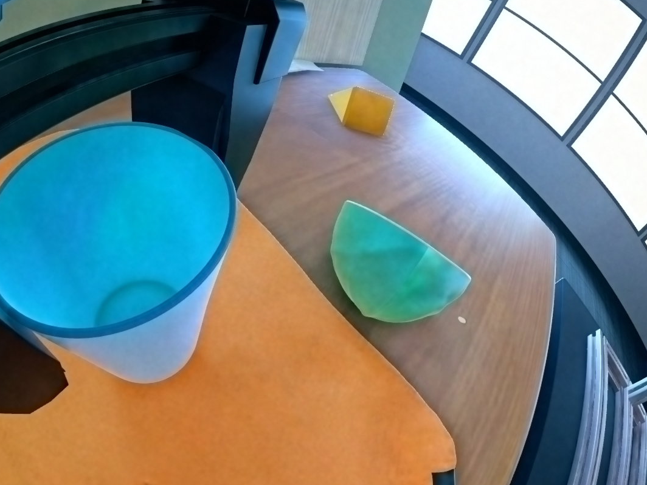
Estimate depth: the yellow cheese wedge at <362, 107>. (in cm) 22.1 cm
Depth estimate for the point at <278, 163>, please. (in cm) 16.7 cm
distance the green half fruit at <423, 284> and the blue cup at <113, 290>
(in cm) 9.4 cm
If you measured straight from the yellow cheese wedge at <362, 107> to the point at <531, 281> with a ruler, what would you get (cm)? 19.0 cm
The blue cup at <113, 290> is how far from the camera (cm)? 7.3 cm
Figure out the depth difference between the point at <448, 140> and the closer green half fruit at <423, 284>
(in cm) 22.7 cm
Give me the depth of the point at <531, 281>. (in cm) 20.1 cm
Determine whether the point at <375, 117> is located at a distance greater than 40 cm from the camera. no
